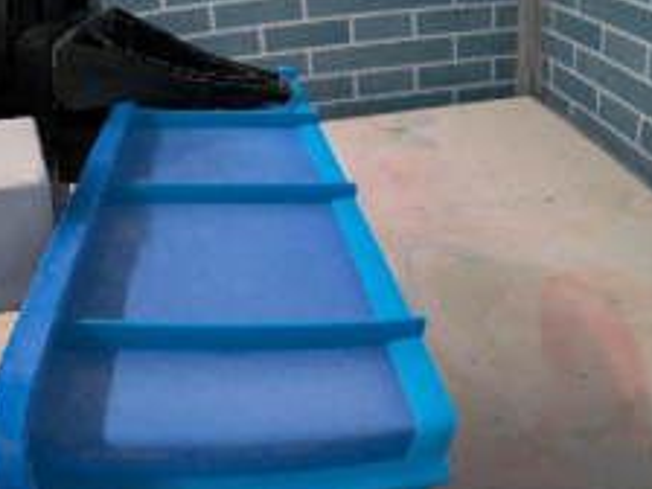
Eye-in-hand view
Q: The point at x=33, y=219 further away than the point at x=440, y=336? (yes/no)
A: No.
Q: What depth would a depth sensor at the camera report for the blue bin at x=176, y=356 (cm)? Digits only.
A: 7.8
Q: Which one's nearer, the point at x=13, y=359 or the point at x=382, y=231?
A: point at x=13, y=359
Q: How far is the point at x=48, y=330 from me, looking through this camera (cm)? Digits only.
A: 6.8
